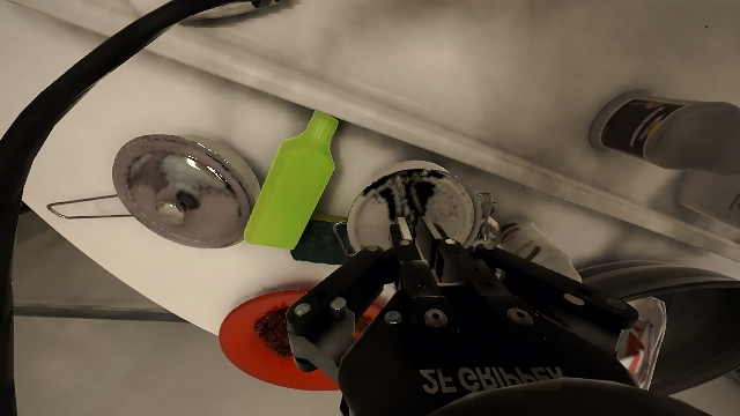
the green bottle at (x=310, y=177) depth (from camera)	16.7 cm
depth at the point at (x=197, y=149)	15.2 cm
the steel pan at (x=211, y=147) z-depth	16.2 cm
